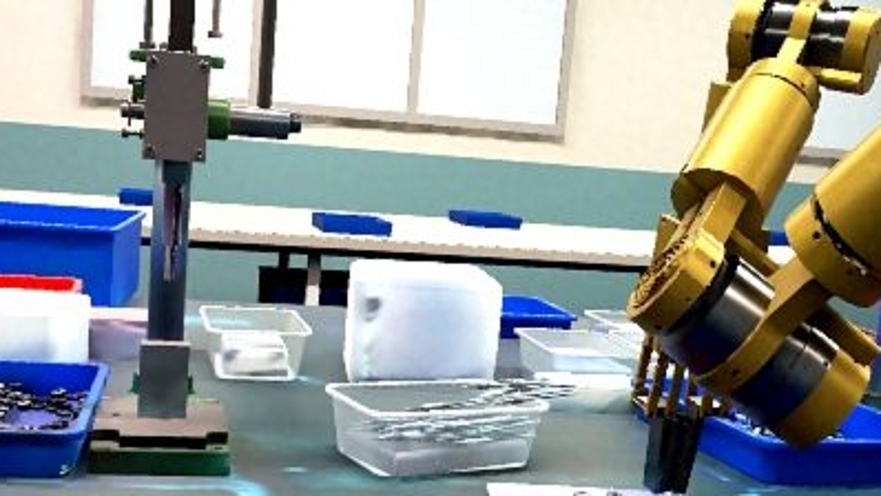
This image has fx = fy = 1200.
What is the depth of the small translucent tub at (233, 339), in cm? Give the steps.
Real span ≈ 11.1 cm
Edge pixels: (208, 342), (302, 345)
Apparent span = √((302 - 208)² + (345 - 342)²) = 94 px
Distance from the camera = focal length · real span / apparent span = 1200 · 11.1 / 94 = 141.7 cm
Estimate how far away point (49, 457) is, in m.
0.980
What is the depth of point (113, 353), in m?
1.490
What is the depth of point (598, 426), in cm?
133.7
